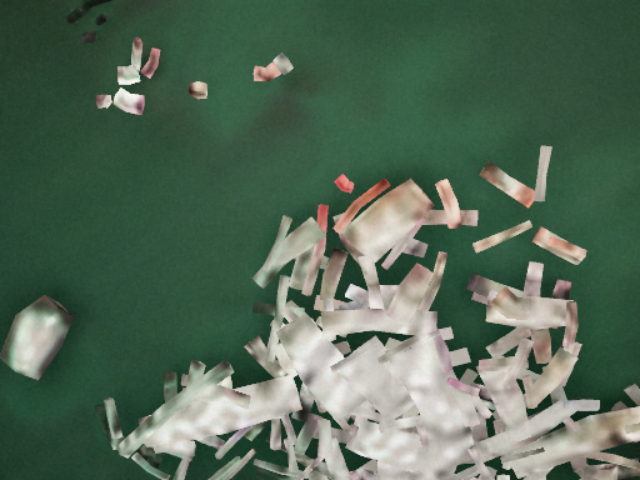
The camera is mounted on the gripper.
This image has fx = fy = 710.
> How much is the distance from the spot at pixel (x=516, y=193) to the silver scrap seen at (x=33, y=344)? (Unit: centimeters)
10.2 cm
> What's the distance to the spot at pixel (x=495, y=396) from the camera position? (Unit: centimeters)
13.7 cm
> how far is it the spot at pixel (x=465, y=350) to the spot at pixel (x=393, y=244)
(Unit: centimeters)
2.8 cm
> So how far away from us is the silver scrap seen at (x=33, y=344) in this picture? (Unit: centimeters)
14.6 cm
> Distance between the spot at pixel (x=344, y=365) and the spot at pixel (x=495, y=396) please
(Unit: centimeters)
3.0 cm
> The spot at pixel (x=263, y=428) — depth? (Unit: centimeters)
14.9 cm
> depth of the spot at pixel (x=344, y=365)
(Unit: centimeters)
13.4 cm
